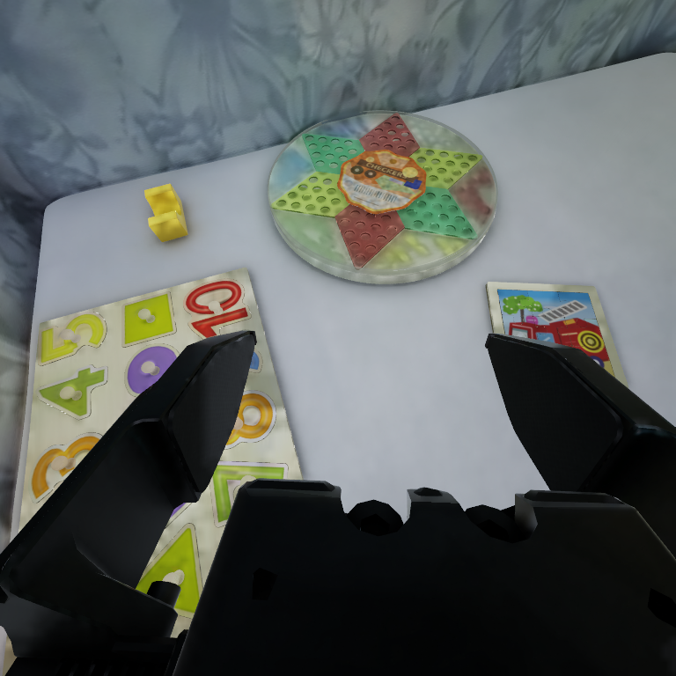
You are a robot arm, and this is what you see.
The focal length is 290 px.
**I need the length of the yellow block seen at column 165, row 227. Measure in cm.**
6.6

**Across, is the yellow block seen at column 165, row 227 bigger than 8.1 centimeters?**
no

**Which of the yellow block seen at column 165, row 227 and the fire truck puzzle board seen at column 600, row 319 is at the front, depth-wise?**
fire truck puzzle board

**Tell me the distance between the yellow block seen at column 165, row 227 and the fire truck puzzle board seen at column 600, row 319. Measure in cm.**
46.8

